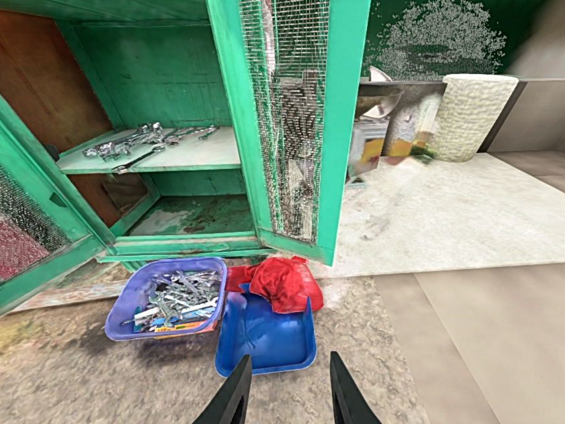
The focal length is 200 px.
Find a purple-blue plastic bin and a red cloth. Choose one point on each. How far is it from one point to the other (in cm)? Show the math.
Purple-blue plastic bin: at (124, 303), depth ≈ 59.3 cm
Red cloth: at (275, 287), depth ≈ 60.1 cm
Difference across the image ≈ 44.9 cm
Depth difference = 60.1 - 59.3 = 0.8 cm
Straight-line distance = √(difference across the image² + depth difference²) = √(44.9² + 0.8²) = 44.9 cm
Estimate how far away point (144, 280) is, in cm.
66.4
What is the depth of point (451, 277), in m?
0.744
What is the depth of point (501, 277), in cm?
74.2
